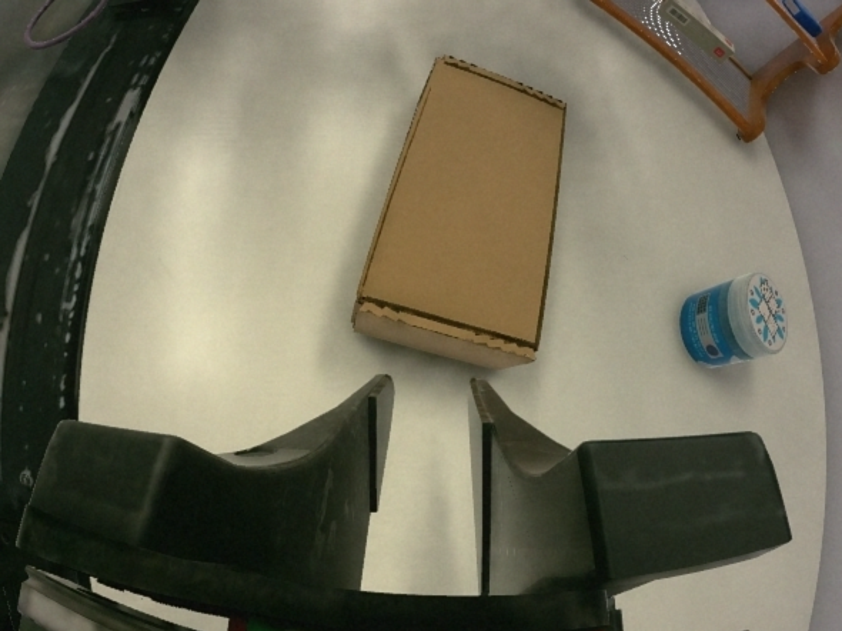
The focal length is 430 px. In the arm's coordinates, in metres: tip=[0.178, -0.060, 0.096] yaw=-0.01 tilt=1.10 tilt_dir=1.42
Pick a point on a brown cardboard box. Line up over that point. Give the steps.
Brown cardboard box: pixel (447, 256)
Going straight down, the gripper lands at: (388, 392)
Offset right in the image ≈ 0.019 m
Offset up in the image ≈ 0.065 m
Image right, in the arm's axes = (cos(yaw), sin(yaw)) = (cos(-0.01), sin(-0.01)) = (1.000, -0.010)
Image up, in the arm's axes = (-sin(yaw), cos(yaw)) = (0.010, 1.000)
Move = offset right × image right + offset up × image up = 0.019 × (1.000, -0.010) + 0.065 × (0.010, 1.000) = (0.020, 0.065) m
Target = tip + move = (0.178, -0.060) + (0.020, 0.065) = (0.198, 0.005) m
Length of the move = √(0.020² + 0.065²) = 0.068 m
Lined up before moving (within 0.02 m)? 0.068 ≥ 0.02, so no
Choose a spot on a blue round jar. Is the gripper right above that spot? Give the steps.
Blue round jar: pixel (698, 326)
Going straight down, the gripper lands at: (388, 392)
Offset right in the image ≈ 0.227 m
Offset up in the image ≈ 0.054 m
Image right, in the arm's axes = (cos(yaw), sin(yaw)) = (cos(-0.01), sin(-0.01)) = (1.000, -0.010)
Image up, in the arm's axes = (-sin(yaw), cos(yaw)) = (0.010, 1.000)
Move = offset right × image right + offset up × image up = 0.227 × (1.000, -0.010) + 0.054 × (0.010, 1.000) = (0.228, 0.052) m
Target = tip + move = (0.178, -0.060) + (0.228, 0.052) = (0.406, -0.008) m
Length of the move = √(0.228² + 0.052²) = 0.234 m
Lined up (within 0.02 m)? 0.234 ≥ 0.02, so no
